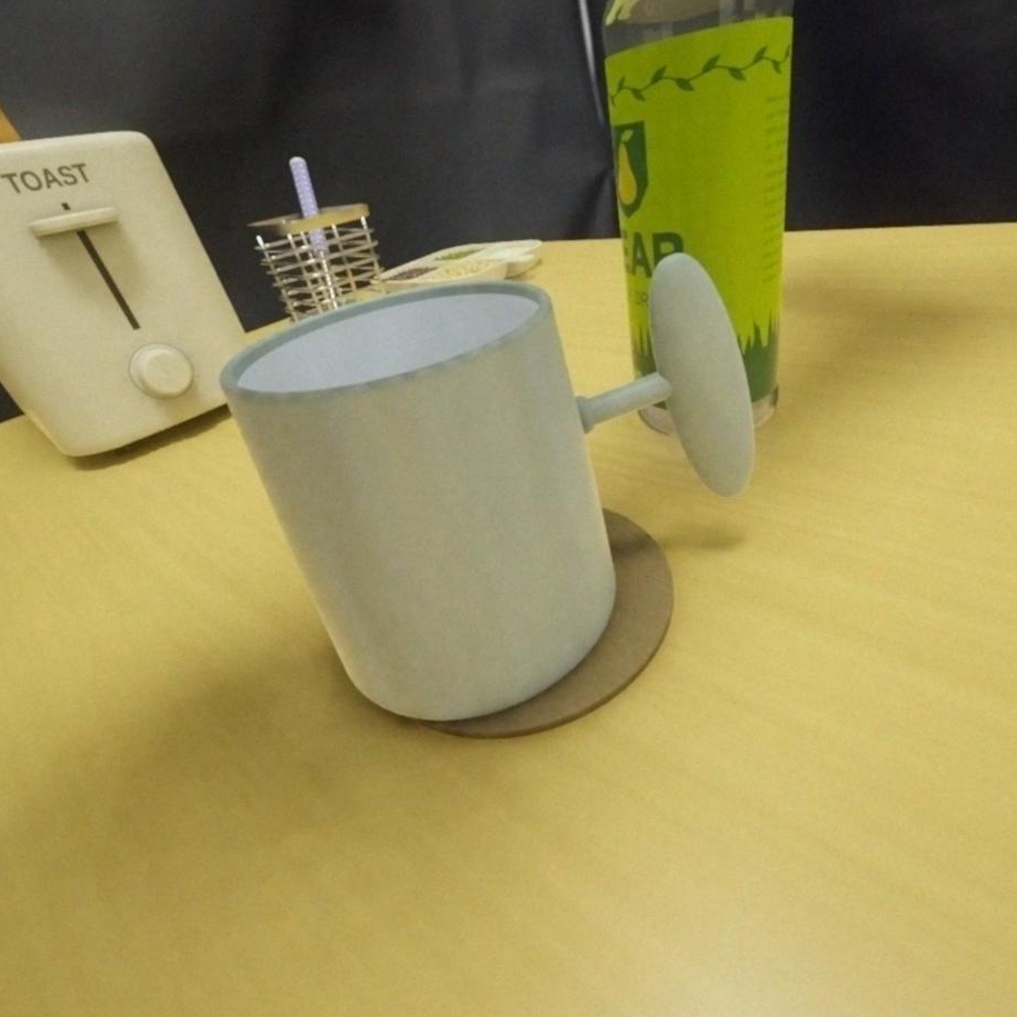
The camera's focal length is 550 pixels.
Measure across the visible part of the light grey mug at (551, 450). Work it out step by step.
Actual size ≈ 12.4 cm
Endpoints: (294, 560), (744, 369)
Size in pixels = √((744 − 294)² + (560 − 369)²) = 489 px
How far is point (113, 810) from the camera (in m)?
0.14
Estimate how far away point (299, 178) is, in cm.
52.7
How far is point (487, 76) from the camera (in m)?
0.91
